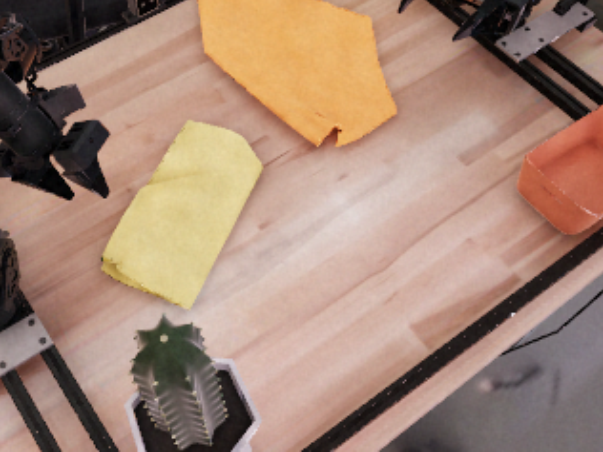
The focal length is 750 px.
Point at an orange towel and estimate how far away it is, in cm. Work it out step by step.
Location: (310, 86)
Edge pixels: (202, 34), (392, 97)
Size in the image = √((392 - 202)² + (97 - 34)²) = 200 px
Actual size ≈ 32.5 cm
Depth = focal length × actual size / size in the image = 750 × 32.5 / 200 = 121.9 cm
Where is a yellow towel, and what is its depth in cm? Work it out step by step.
Location: (199, 176)
Edge pixels: (141, 189), (228, 233)
Size in the image = √((228 - 141)² + (233 - 189)²) = 97 px
Actual size ≈ 14.1 cm
Depth = focal length × actual size / size in the image = 750 × 14.1 / 97 = 109.0 cm
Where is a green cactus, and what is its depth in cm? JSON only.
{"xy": [186, 412], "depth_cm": 68.3}
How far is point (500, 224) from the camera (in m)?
1.060
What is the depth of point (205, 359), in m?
0.628
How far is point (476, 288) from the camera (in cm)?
100.4
